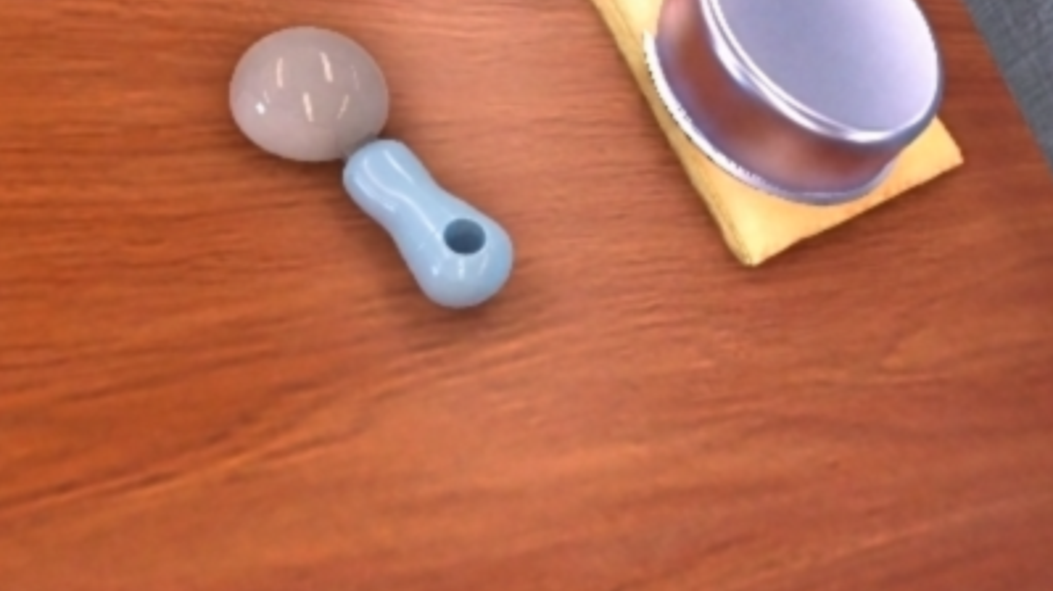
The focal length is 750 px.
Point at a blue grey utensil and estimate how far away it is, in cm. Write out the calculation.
Pixel: (323, 91)
Opposite edges: (253, 45), (509, 274)
Span in pixels = √((509 − 253)² + (274 − 45)²) = 343 px
Actual span ≈ 7.8 cm
Distance = focal length × actual span ÷ span in pixels = 750 × 7.8 ÷ 343 = 17.1 cm
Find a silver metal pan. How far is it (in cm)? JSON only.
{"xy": [829, 109], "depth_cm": 20.6}
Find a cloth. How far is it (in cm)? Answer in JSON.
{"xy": [777, 222], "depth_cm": 21.7}
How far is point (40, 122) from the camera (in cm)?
16.3
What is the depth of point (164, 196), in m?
0.166
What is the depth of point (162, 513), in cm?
14.1
